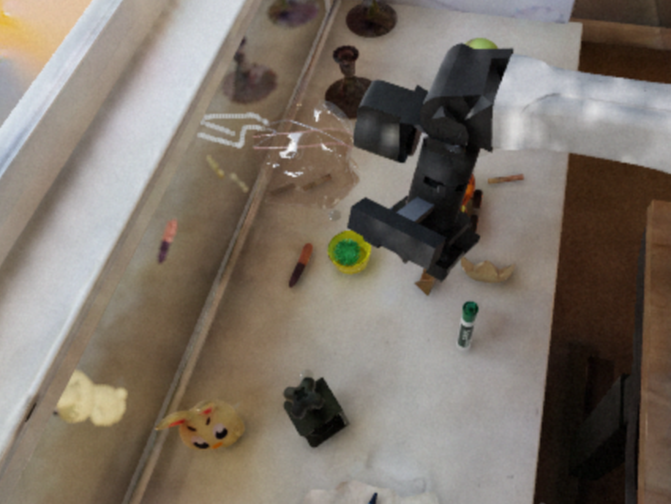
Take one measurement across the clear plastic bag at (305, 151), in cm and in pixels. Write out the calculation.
Real span ≈ 16.5 cm
Opposite edges: (298, 101), (313, 208)
Apparent span = sqrt((313 - 298)^2 + (208 - 101)^2) = 108 px
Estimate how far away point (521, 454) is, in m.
0.65
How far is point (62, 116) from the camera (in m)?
0.50
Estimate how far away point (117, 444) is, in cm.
59.4
